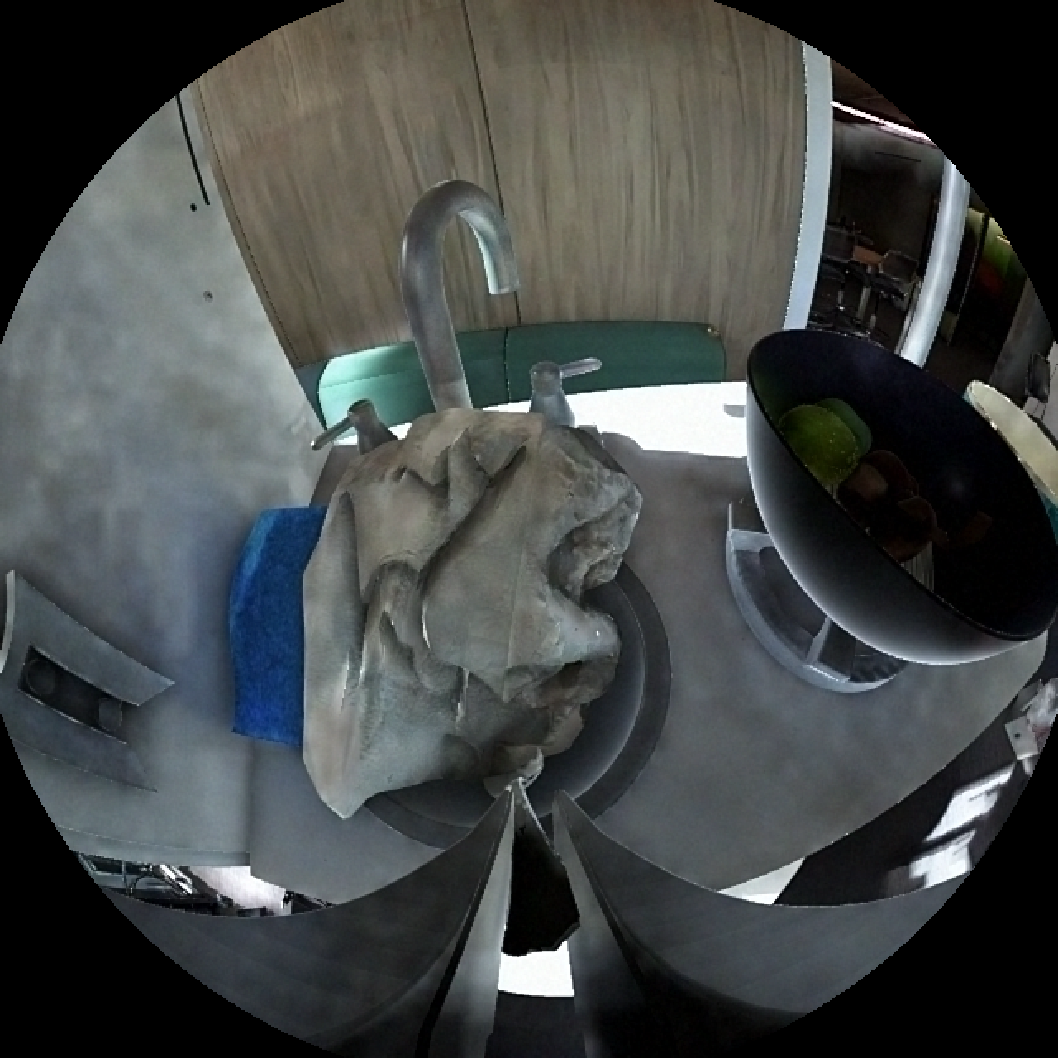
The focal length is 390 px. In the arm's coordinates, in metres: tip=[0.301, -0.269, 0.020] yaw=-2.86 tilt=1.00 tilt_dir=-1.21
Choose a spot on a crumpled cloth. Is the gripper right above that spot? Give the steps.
Crumpled cloth: at (513, 671)
Where the gripper would land: (548, 794)
Error right in the image ≈ -0.011 m
Error up in the image ≈ 0.051 m
Image right, in the arm's axes = (cos(yaw), sin(yaw)) = (cos(-2.86), sin(-2.86)) = (-0.961, -0.278)
Image up, in the arm's axes = (-sin(yaw), cos(yaw)) = (0.278, -0.961)
Move = error right × image right + error up × image up = -0.011 × (-0.961, -0.278) + 0.051 × (0.278, -0.961) = (0.025, -0.046) m
New position = tip + move = (0.301, -0.269) + (0.025, -0.046) = (0.326, -0.315) m
Distance to move = √(0.025² + (-0.046)²) = 0.052 m
Lined up (within 0.02 m)? 0.052 ≥ 0.02, so no
